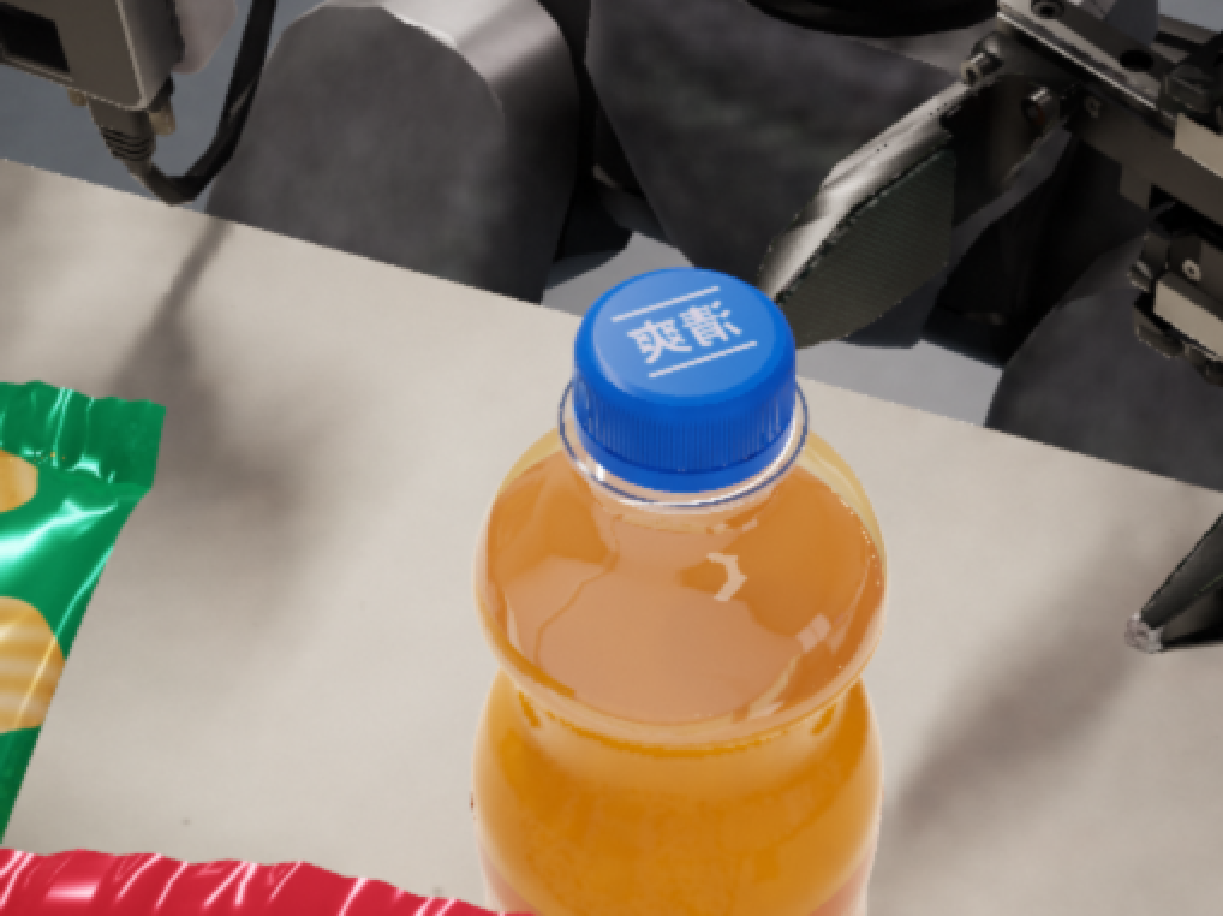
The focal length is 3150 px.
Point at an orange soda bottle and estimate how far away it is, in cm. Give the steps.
Position in the image: (690, 715)
Edges: (488, 647), (877, 647)
Size in pixels = 877 − 488 = 389 px
Actual size ≈ 5.2 cm
Depth = focal length × actual size / size in pixels = 3150 × 5.2 / 389 = 42.1 cm
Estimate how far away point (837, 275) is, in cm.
51.7
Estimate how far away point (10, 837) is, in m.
0.530
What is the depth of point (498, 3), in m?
0.860
